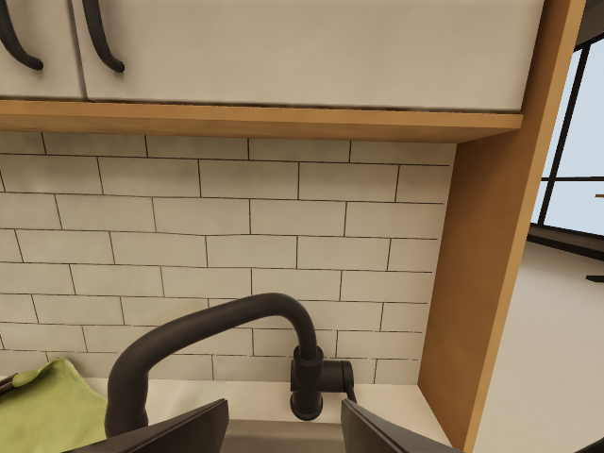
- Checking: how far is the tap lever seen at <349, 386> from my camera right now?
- 0.217 metres
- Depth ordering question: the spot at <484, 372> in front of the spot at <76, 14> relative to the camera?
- no
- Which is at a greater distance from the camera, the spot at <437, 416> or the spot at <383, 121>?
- the spot at <437, 416>
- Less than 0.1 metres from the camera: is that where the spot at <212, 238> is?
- no
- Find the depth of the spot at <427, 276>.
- 0.239 metres
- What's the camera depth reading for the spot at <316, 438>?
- 0.206 metres
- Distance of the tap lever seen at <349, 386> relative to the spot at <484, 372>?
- 0.117 metres
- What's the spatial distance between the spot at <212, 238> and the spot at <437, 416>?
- 0.303 metres
